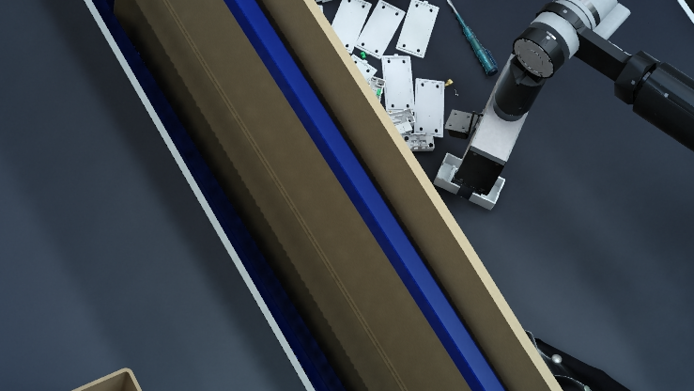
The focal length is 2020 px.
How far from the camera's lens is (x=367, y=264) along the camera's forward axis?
2229 millimetres

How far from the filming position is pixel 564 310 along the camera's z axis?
239.8 centimetres

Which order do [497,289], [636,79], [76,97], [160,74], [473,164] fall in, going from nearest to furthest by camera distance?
[497,289] < [636,79] < [473,164] < [76,97] < [160,74]

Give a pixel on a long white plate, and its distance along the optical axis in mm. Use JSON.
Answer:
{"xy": [419, 20], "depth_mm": 2524}

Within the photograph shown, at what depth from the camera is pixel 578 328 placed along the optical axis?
2.392 m

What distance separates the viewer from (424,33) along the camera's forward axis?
8.261ft

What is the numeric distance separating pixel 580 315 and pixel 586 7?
429mm

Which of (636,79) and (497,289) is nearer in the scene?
(497,289)

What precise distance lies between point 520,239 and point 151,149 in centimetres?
45.4

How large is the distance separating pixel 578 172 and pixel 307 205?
0.367m

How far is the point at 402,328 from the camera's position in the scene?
2.220 m

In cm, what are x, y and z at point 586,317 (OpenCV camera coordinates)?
(28.5, 14.5, 240.0)

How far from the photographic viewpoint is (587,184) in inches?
97.36

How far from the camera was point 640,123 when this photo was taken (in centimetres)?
252.1

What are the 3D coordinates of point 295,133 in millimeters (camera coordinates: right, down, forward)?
(-58, -69, 2251)

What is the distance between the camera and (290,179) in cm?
233.6

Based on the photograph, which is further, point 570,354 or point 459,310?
point 570,354

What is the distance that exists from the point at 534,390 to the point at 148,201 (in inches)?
23.98
